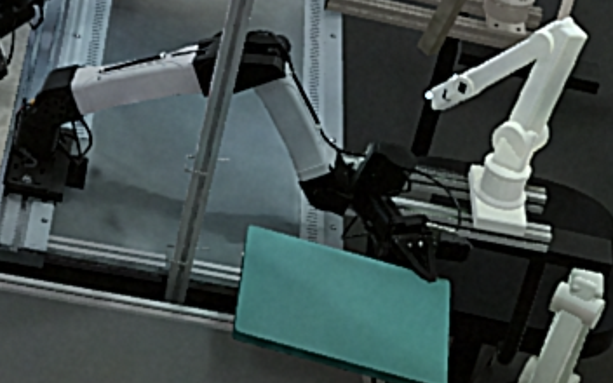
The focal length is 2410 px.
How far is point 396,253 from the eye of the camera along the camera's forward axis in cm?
357.4

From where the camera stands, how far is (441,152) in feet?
17.91

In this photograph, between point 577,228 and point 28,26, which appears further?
point 577,228

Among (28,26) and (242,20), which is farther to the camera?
(28,26)

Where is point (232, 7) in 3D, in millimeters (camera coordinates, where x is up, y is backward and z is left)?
(250, -3282, 101)

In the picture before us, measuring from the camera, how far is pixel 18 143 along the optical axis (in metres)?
3.67

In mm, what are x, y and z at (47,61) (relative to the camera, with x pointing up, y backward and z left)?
(214, -3962, 426)

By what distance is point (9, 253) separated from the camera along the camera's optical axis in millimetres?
3530

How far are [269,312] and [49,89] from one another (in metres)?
0.50

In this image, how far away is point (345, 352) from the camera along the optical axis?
3.38 meters

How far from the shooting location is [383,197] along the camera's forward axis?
142.68 inches

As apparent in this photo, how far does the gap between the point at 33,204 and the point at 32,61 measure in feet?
1.39

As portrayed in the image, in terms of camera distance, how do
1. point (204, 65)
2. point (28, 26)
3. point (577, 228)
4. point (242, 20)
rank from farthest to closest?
point (577, 228) → point (28, 26) → point (204, 65) → point (242, 20)

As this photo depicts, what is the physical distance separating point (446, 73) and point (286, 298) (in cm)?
193.4

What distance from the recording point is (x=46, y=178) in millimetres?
3638

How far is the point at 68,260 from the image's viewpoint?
3.56 metres

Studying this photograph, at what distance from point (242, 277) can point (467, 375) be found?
1.10 meters
